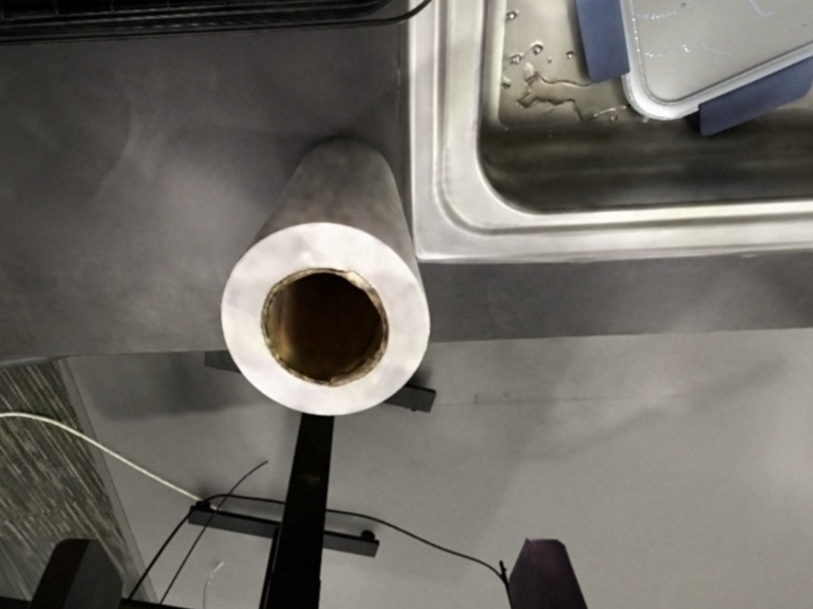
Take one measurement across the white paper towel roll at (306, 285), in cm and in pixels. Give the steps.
True size ≈ 6.2 cm
Opposite edges: (221, 308), (415, 257)
Size in pixels = sqrt((415 - 221)^2 + (308 - 257)^2) = 201 px
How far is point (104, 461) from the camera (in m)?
1.583
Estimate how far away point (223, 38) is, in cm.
30.1
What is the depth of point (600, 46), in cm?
39.4
